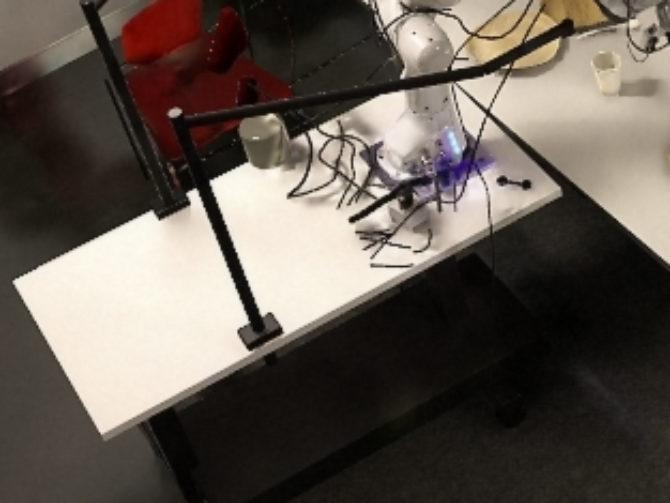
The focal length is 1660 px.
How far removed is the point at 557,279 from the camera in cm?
472.7

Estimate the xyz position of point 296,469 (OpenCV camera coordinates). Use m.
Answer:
(-0.097, 0.548, 4.172)

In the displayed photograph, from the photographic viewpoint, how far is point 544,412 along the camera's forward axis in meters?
4.40

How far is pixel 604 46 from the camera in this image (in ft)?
13.95

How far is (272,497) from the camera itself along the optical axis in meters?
4.17

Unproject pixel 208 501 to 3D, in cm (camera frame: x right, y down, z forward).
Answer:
(-31.5, 62.5, 416.3)

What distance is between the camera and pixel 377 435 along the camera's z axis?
13.869 ft

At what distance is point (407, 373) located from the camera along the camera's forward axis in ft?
14.16

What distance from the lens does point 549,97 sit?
416.0cm

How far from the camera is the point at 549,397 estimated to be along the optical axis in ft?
14.55

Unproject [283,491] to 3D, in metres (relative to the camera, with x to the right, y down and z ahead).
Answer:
(-0.129, 0.603, 4.180)

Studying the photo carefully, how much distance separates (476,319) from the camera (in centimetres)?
439.5
